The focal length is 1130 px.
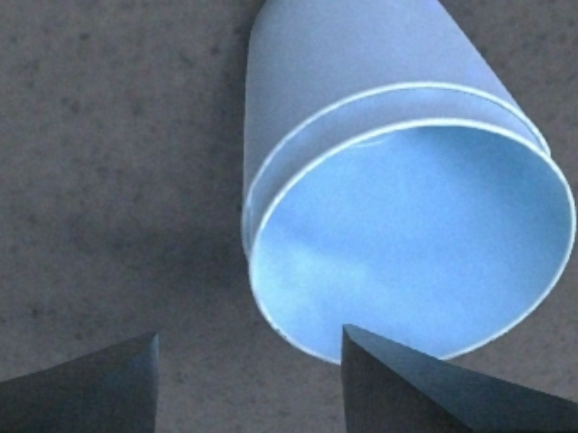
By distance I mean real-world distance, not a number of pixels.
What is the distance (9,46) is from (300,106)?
0.111 m

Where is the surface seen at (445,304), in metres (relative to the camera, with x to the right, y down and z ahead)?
(0.042, 0.024, 0.304)

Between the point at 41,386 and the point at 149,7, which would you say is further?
the point at 149,7

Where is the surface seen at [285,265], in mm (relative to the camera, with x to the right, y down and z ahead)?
(-1, 13, 300)

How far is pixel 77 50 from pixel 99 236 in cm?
7.3

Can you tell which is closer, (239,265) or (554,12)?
(554,12)

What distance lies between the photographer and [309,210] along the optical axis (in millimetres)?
325

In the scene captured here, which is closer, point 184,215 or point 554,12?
point 554,12

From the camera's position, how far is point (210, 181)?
373 mm

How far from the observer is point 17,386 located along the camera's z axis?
0.147 m

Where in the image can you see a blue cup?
[311, 26]

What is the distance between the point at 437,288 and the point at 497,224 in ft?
0.078

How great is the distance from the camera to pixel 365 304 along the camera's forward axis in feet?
1.006

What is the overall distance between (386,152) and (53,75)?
0.103 metres

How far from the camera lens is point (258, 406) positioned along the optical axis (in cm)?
44.8

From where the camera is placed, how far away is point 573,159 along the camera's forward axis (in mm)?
387

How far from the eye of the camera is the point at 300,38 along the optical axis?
290 mm

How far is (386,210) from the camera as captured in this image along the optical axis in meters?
0.331
